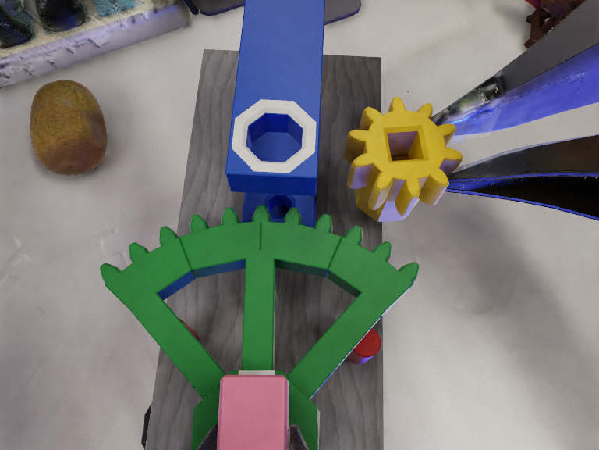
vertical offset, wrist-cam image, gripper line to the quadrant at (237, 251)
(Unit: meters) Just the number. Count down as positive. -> -0.018
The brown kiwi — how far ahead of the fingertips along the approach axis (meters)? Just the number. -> 0.282
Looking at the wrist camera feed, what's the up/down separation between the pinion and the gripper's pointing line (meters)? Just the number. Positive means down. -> -0.041
